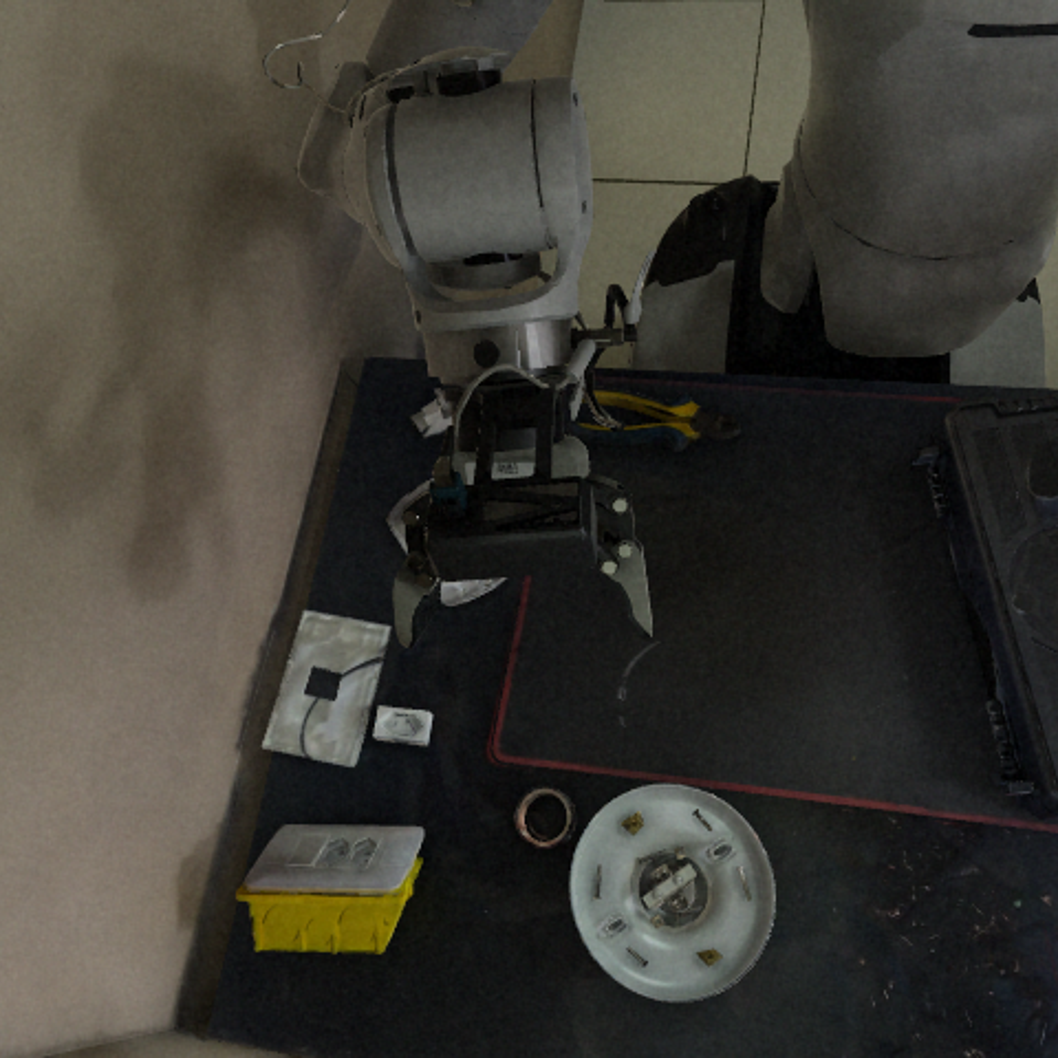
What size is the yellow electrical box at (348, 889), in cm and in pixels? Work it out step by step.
True size ≈ 12.1 cm
Opposite edges: (240, 886), (411, 891)
Apparent size = √((411 − 240)² + (891 − 886)²) = 171 px
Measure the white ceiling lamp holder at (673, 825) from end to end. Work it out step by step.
True size ≈ 14.1 cm
Opposite edges: (599, 966), (745, 820)
Apparent size = √((745 − 599)² + (966 − 820)²) = 206 px
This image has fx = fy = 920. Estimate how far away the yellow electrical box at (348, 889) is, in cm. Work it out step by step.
Distance from the camera = focal length × true size ÷ apparent size = 920 × 12.1 ÷ 171 = 65.1 cm
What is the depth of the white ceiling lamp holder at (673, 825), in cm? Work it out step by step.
Distance from the camera = focal length × true size ÷ apparent size = 920 × 14.1 ÷ 206 = 63.0 cm
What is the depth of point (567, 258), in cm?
43.1
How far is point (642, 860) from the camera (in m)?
0.65
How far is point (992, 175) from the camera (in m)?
0.65
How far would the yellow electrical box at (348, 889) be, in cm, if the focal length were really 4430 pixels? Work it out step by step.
Distance from the camera = focal length × true size ÷ apparent size = 4430 × 12.1 ÷ 171 = 313.5 cm
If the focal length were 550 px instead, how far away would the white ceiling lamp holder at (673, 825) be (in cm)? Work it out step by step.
Distance from the camera = focal length × true size ÷ apparent size = 550 × 14.1 ÷ 206 = 37.6 cm
